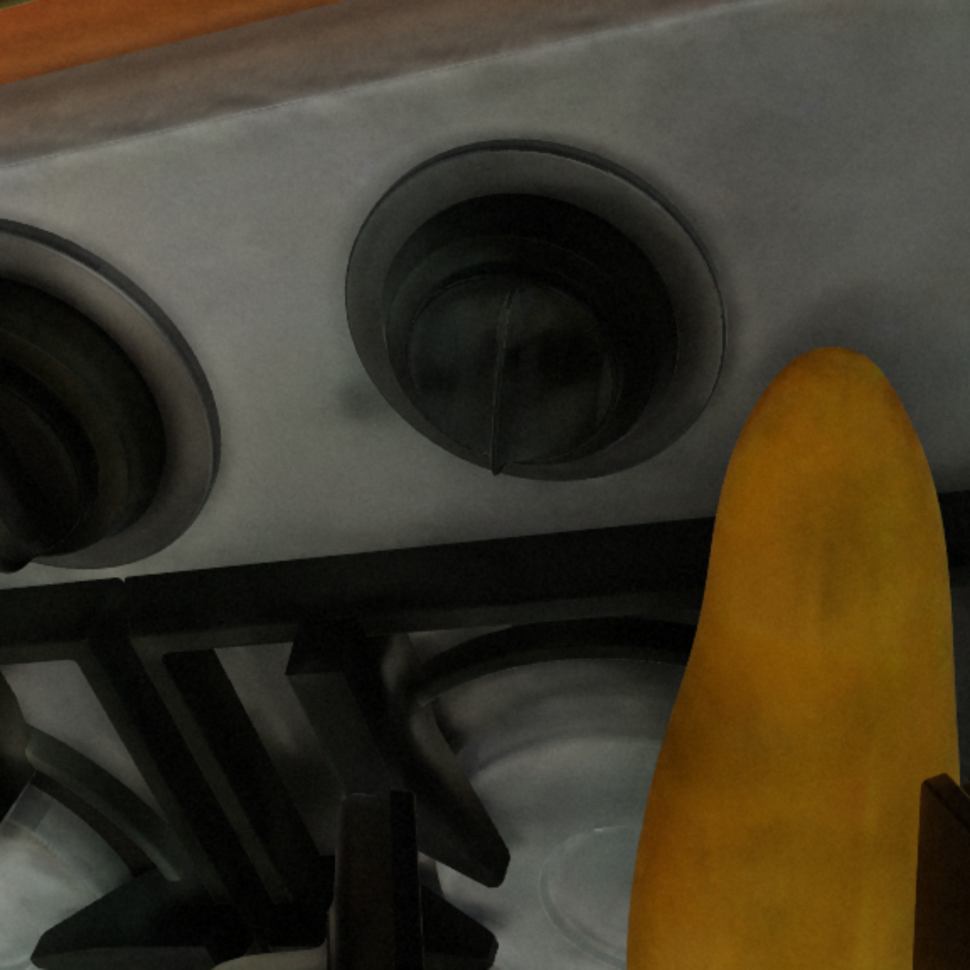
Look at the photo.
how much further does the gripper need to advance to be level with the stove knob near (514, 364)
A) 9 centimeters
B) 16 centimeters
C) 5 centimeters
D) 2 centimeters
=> C
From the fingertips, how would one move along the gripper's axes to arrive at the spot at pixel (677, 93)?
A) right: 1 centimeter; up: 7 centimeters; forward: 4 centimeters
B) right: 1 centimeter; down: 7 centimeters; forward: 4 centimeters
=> A
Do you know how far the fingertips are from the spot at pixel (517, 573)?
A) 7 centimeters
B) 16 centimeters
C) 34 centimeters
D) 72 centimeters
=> A
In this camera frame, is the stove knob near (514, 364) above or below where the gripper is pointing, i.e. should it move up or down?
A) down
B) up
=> B
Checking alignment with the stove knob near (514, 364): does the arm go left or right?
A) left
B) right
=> A
